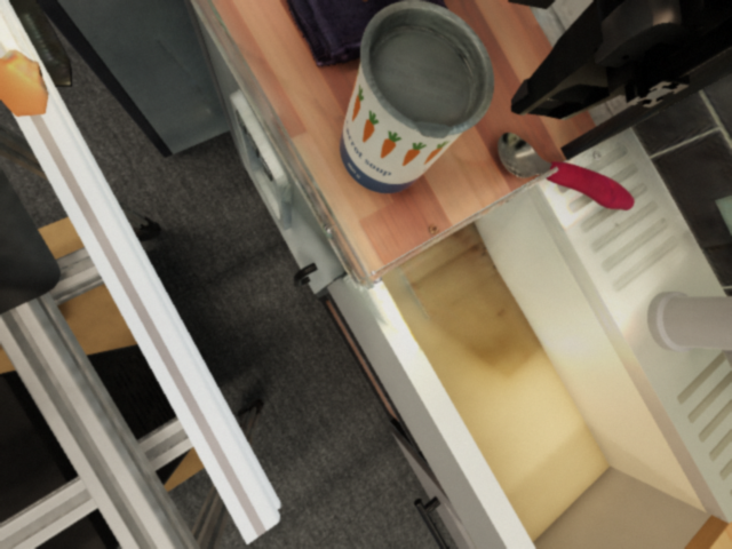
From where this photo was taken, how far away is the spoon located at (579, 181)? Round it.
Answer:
around 24 centimetres
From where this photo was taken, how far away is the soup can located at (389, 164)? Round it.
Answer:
around 17 centimetres
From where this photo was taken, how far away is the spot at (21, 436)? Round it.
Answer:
around 22 centimetres
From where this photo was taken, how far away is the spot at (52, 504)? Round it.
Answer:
around 17 centimetres
